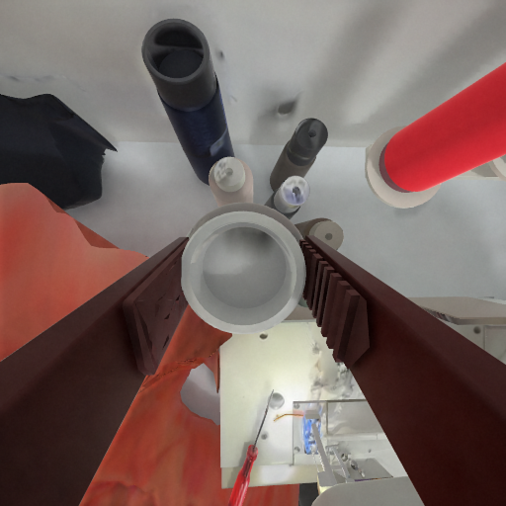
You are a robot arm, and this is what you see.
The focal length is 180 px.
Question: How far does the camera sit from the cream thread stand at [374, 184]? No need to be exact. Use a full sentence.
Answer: Seen from the camera, the cream thread stand at [374, 184] lies at a depth of 16 cm.

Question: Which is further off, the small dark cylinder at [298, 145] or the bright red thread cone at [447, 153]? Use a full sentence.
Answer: Of the small dark cylinder at [298, 145] and the bright red thread cone at [447, 153], the more remote from the camera is the small dark cylinder.

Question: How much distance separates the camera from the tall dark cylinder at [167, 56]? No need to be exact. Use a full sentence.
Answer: The camera sees the tall dark cylinder at [167, 56] at a depth of 14 cm.

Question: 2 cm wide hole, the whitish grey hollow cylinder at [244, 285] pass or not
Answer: No.

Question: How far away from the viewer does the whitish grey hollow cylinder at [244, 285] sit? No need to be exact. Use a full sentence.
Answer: The whitish grey hollow cylinder at [244, 285] sits 8 cm from the camera.

